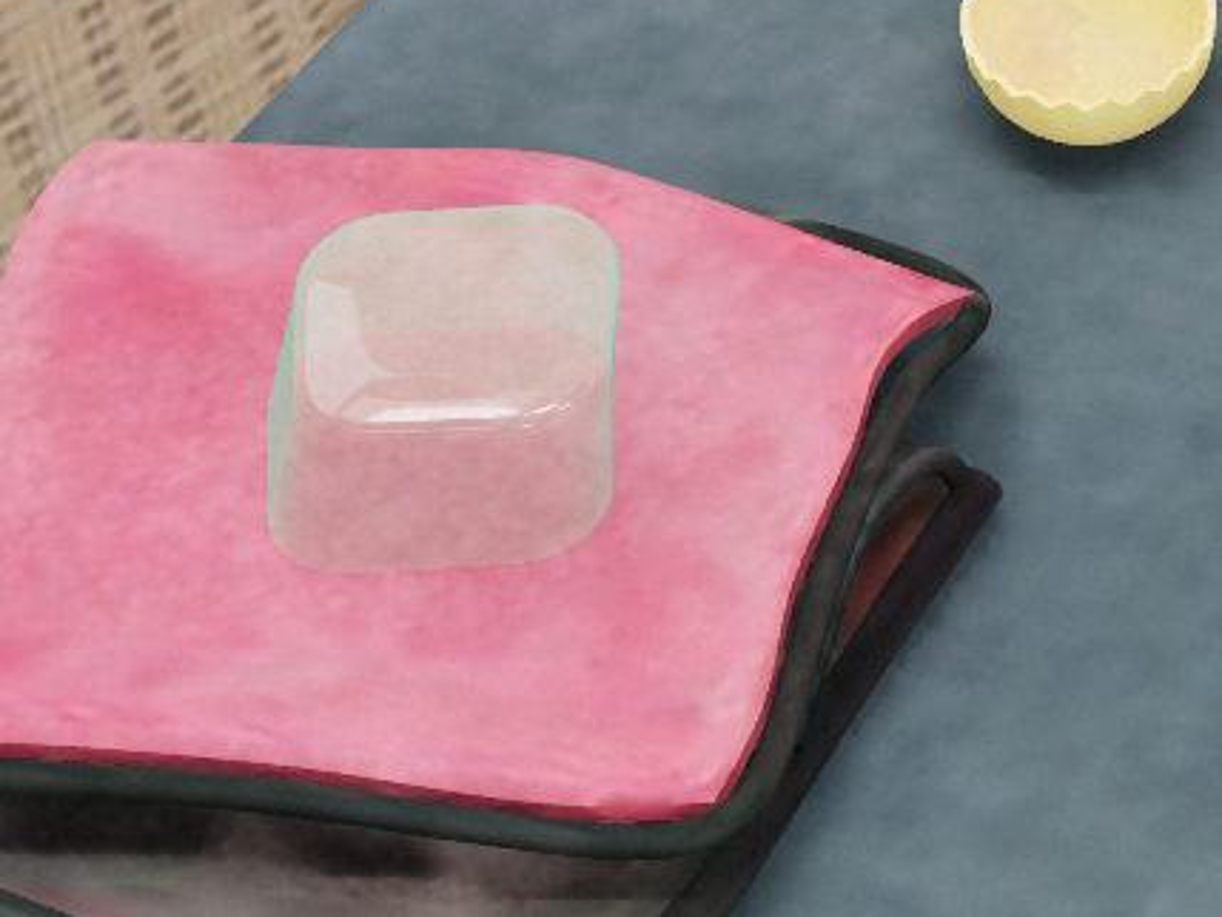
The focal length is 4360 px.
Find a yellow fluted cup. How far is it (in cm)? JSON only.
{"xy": [1100, 21], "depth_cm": 81.3}
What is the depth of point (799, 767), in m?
0.70
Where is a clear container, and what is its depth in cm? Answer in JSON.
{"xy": [425, 323], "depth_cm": 69.9}
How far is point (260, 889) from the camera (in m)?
0.69
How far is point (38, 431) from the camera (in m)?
0.73
